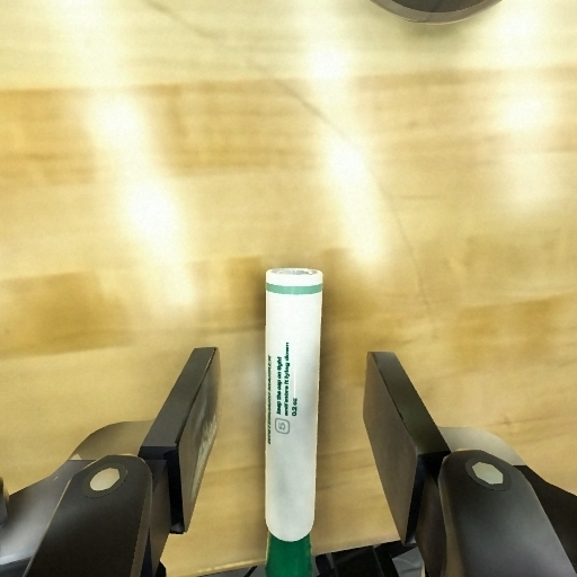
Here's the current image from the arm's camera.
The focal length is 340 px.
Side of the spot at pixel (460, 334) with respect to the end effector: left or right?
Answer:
Going by the photo, right.
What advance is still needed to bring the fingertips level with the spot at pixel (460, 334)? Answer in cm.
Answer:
3cm more.
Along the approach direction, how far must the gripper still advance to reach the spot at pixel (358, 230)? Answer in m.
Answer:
Roughly 0.03m ahead of the tips.
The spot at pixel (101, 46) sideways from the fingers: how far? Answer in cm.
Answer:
Should be 5cm left.
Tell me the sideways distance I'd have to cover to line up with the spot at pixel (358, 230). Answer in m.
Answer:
Just about 0.02m right.
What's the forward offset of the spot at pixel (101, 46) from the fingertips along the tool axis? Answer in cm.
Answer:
3cm in the pointing direction.
